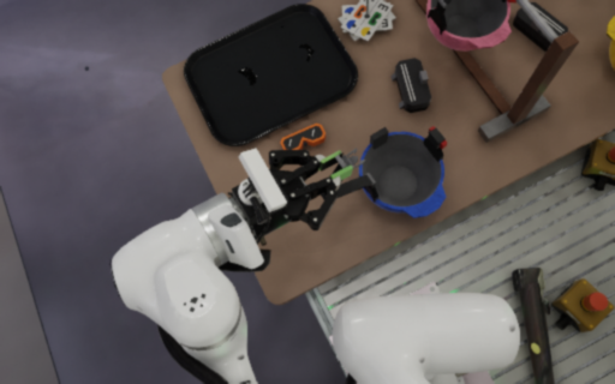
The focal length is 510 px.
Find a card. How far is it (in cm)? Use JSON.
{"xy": [351, 25], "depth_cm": 114.4}
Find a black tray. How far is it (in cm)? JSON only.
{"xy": [266, 99], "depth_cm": 111.8}
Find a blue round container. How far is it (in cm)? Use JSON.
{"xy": [396, 169], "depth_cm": 103.8}
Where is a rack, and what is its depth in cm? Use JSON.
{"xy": [538, 105], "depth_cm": 104.1}
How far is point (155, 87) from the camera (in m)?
2.19
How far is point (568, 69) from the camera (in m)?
1.09
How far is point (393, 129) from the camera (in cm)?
107.5
